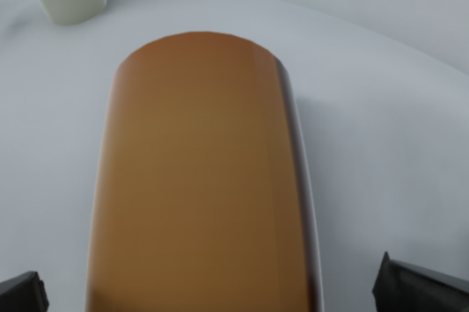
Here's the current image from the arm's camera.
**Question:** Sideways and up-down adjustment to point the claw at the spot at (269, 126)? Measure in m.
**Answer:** 0.012 meters to the right; 0.040 meters up.

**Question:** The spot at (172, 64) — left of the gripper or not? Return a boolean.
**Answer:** True

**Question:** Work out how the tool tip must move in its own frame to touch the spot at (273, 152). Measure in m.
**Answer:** 0.012 meters to the right; 0.035 meters up; 0.007 meters forward.

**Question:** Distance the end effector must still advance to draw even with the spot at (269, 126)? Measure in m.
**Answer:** 0.013 meters.

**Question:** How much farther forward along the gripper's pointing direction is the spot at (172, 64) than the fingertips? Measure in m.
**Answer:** 0.024 meters.

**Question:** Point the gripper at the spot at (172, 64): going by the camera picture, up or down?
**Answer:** Up.

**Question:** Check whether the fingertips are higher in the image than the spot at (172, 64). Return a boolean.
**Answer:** False.

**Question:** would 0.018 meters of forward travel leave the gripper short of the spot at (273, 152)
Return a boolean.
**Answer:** False

